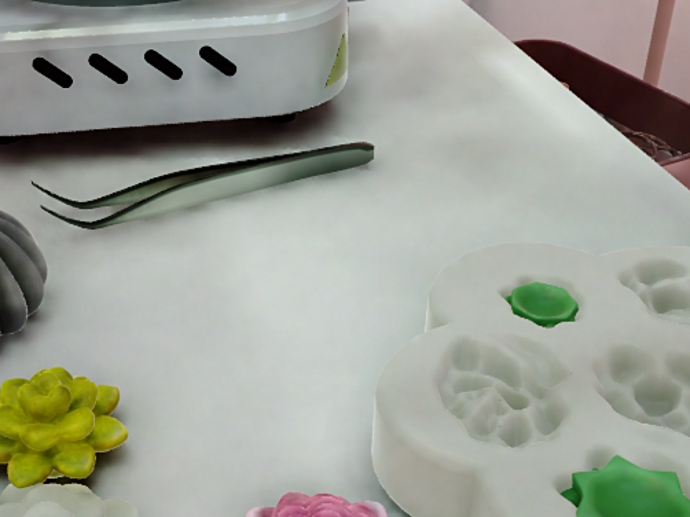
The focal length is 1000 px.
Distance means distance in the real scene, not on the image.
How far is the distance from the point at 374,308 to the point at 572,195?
9.3 cm

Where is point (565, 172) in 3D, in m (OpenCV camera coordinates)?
(0.075, -0.030, 0.349)

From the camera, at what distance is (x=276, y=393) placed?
0.25 meters

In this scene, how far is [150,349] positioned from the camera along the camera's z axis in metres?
0.26

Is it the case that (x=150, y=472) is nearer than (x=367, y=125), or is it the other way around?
(x=150, y=472)

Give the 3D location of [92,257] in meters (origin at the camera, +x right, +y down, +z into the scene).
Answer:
(-0.076, 0.000, 0.296)

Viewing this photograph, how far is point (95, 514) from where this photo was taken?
200 mm

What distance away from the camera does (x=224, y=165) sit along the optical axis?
32.7cm

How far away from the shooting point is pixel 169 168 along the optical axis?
0.34m

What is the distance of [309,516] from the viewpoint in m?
0.20

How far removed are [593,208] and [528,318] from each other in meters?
0.10

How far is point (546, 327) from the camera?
0.24m

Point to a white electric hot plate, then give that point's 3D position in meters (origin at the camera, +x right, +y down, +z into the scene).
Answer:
[261,26], at (-0.028, -0.078, 0.330)

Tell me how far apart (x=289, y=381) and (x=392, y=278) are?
0.06 m

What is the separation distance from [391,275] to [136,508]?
0.359 ft

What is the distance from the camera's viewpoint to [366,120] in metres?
0.38
